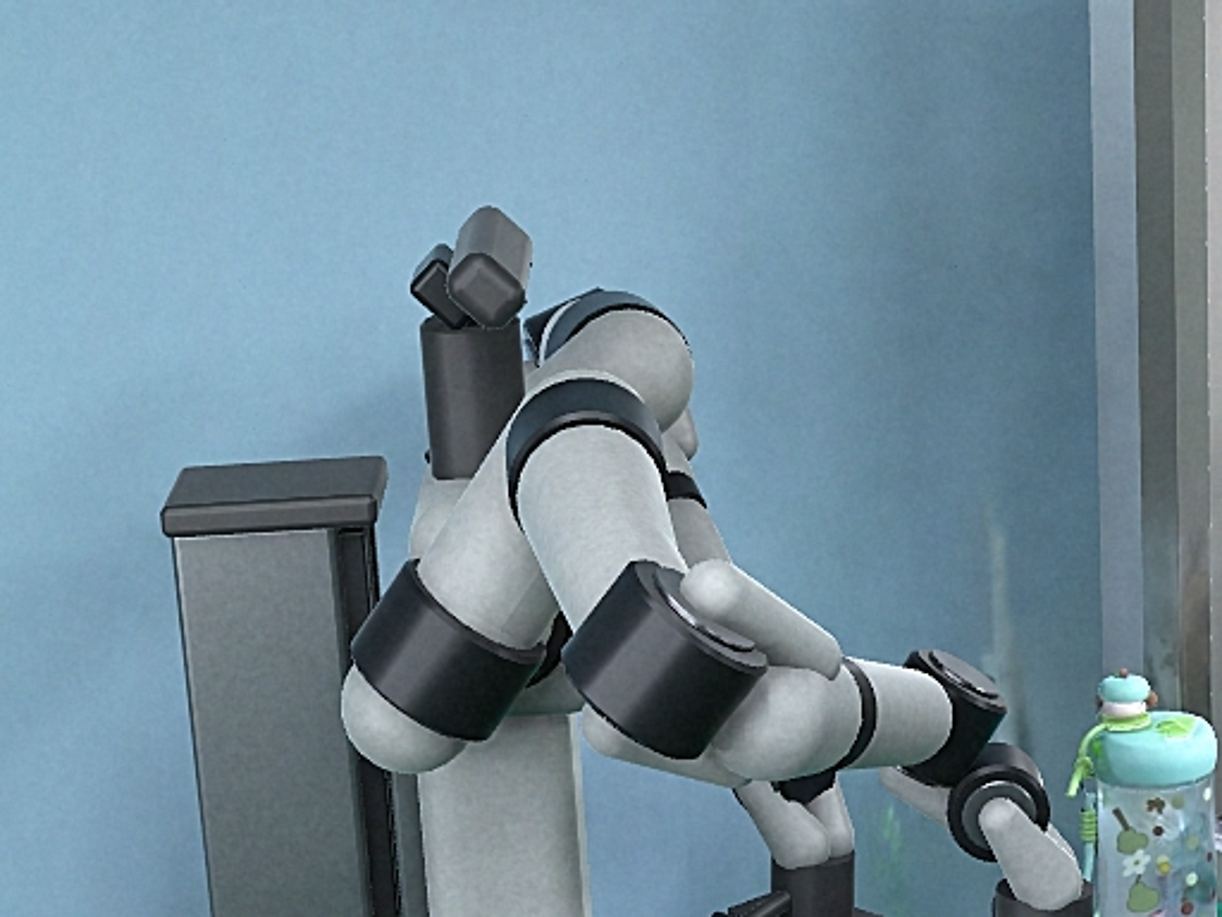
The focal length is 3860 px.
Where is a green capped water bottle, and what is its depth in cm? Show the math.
Location: (1165, 908)
Opposite edges: (1098, 862), (1217, 860)
Span in pixels = sqrt((1217 - 1098)^2 + (862 - 860)^2) = 119 px
Actual span: about 8.6 cm
Depth = focal length * actual span / span in pixels = 3860 * 8.6 / 119 = 279.0 cm
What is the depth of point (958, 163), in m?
3.126
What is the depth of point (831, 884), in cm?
257.5
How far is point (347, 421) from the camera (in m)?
2.728
